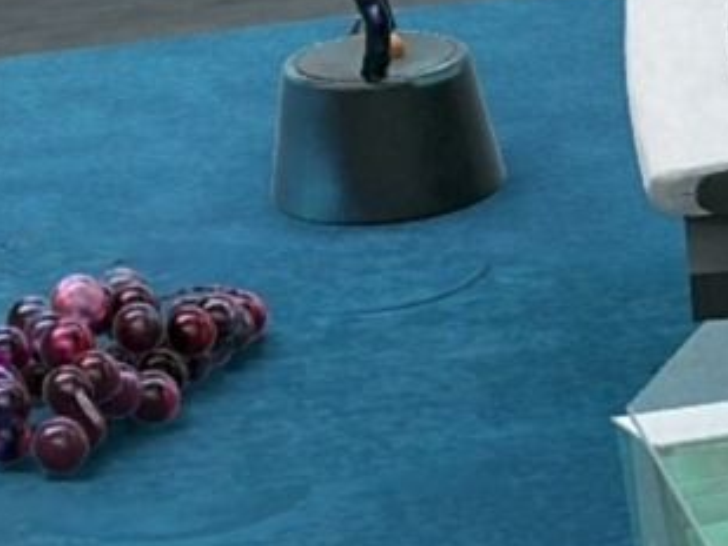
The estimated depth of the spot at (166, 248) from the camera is 212 cm.
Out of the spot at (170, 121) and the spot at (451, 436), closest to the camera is the spot at (451, 436).
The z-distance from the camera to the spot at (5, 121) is 231 cm.
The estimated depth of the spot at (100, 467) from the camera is 189 cm.
